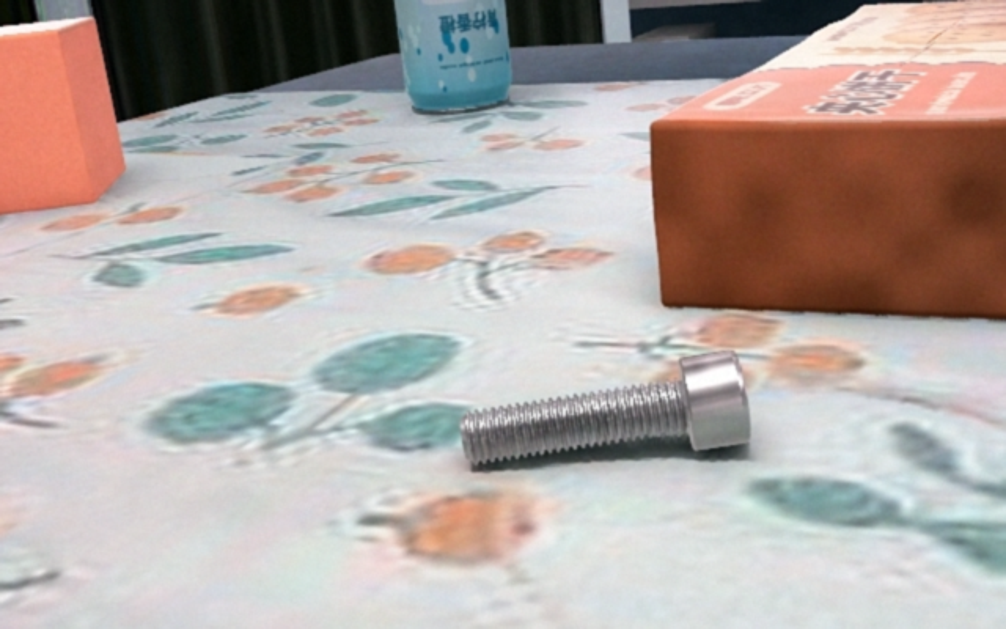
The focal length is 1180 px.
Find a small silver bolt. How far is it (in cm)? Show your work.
Pixel: (706, 408)
Edges: (462, 438), (746, 395)
Apparent size = √((746 − 462)² + (438 − 395)²) = 287 px
True size ≈ 5.0 cm
Depth = focal length × true size / apparent size = 1180 × 5.0 / 287 = 20.6 cm
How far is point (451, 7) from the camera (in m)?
0.574
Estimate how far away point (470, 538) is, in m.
0.190
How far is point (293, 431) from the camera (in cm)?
23.8
